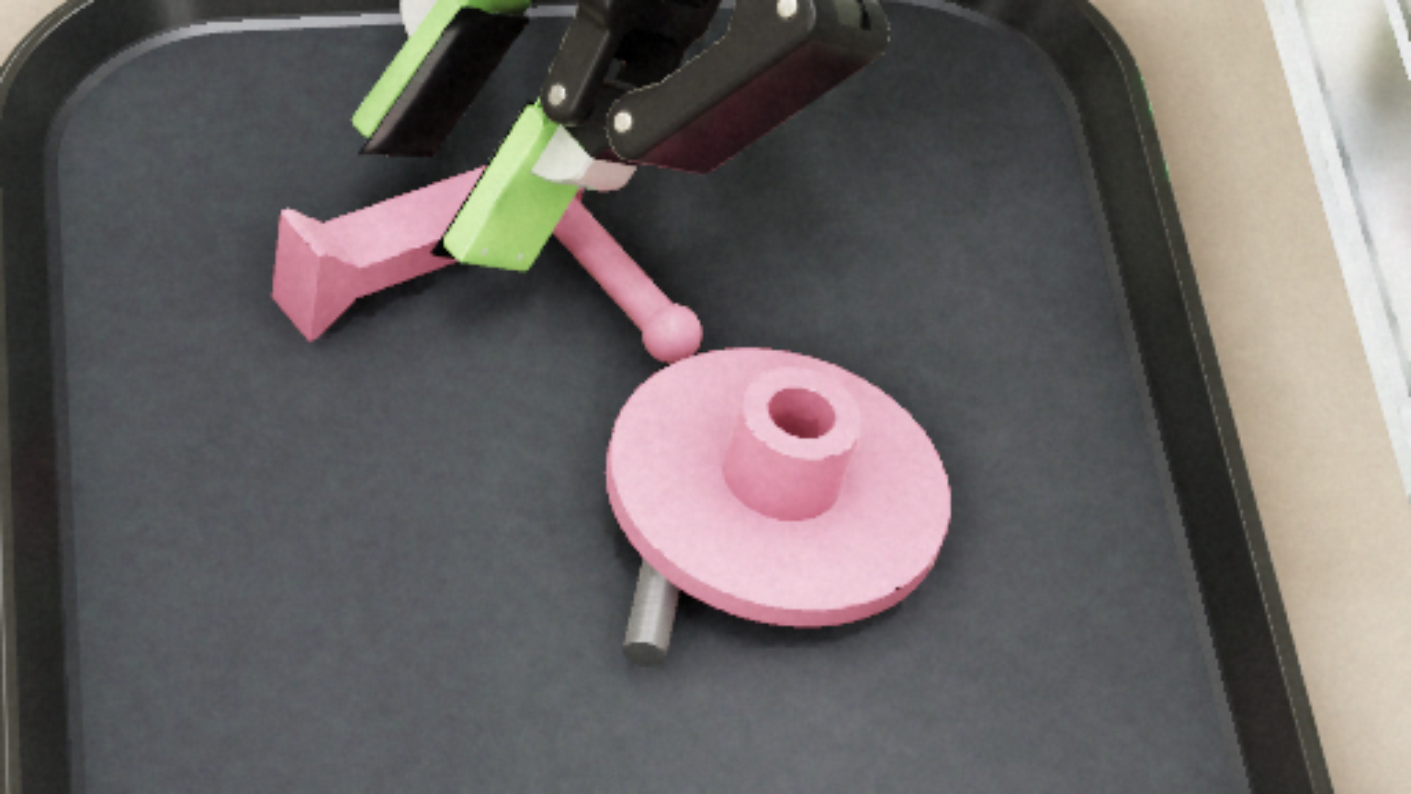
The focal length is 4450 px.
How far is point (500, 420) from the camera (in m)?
0.966
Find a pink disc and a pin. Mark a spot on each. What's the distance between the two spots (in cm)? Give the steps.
Pink disc: at (706, 489), depth: about 93.9 cm
Pin: at (654, 585), depth: about 92.7 cm
Difference across the image: about 2.3 cm
Depth difference = 93.9 - 92.7 = 1.2 cm
Straight-line distance = sqrt(difference across the image^2 + depth difference^2) = sqrt(2.3^2 + 1.2^2) = 2.6 cm
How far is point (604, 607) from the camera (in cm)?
93.4
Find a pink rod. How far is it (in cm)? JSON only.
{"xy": [409, 232], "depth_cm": 98.1}
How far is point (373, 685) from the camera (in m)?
0.917
